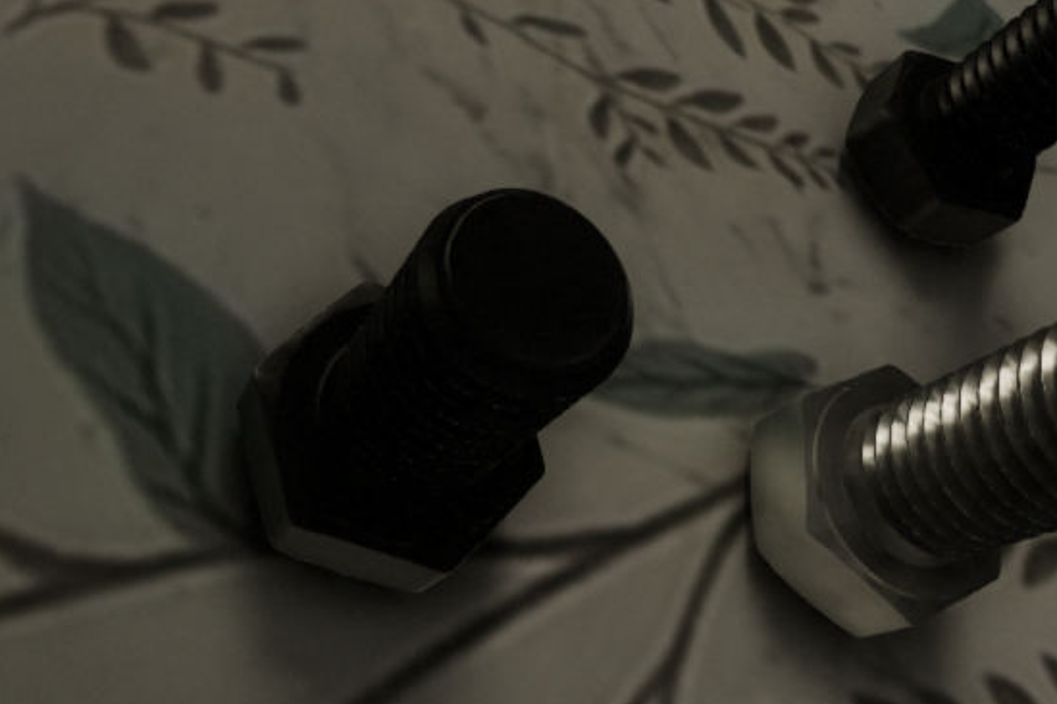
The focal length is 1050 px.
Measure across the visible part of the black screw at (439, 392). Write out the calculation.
Real span ≈ 2.2 cm
Edges: (343, 296), (533, 486)
Span in pixels = sqrt((533 - 343)^2 + (486 - 296)^2) = 269 px
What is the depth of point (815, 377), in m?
0.116
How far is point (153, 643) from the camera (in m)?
0.079
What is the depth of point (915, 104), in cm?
12.4
